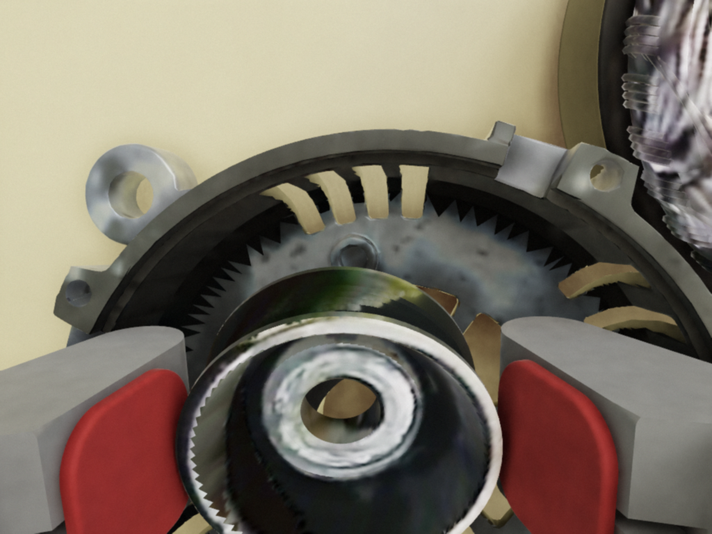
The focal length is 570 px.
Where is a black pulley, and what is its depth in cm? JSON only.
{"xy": [256, 465], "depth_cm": 12.3}
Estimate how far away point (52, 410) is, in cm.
8.4
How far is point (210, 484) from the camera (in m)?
0.11
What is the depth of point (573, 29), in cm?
13.0
